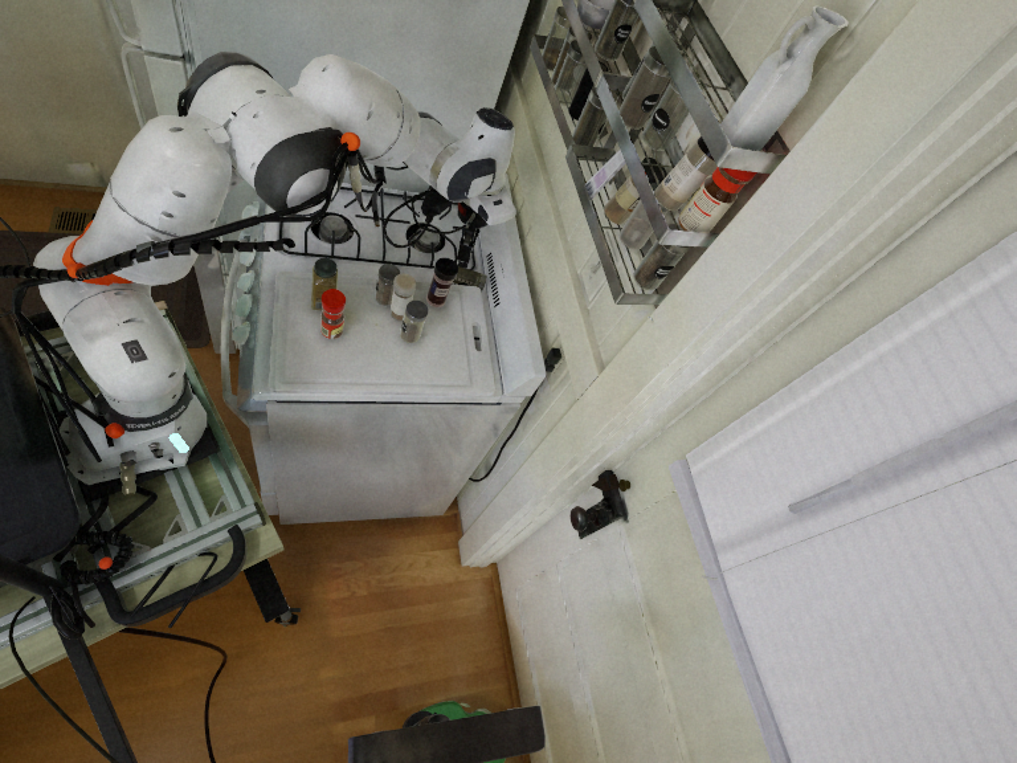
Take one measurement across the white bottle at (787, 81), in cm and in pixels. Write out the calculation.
Actual size: about 5.3 cm
Endpoints: (761, 63), (804, 93)
Size in the image = sqrt((804 - 761)^2 + (93 - 63)^2) = 52 px
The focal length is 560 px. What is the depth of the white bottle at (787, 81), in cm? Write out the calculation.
Distance from the camera = focal length * actual size / size in the image = 560 * 5.3 / 52 = 57.1 cm
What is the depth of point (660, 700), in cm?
107.3
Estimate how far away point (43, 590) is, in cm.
82.8
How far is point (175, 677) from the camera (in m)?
1.582
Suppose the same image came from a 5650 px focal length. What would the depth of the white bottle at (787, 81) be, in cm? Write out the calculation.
Distance from the camera = focal length * actual size / size in the image = 5650 * 5.3 / 52 = 575.9 cm
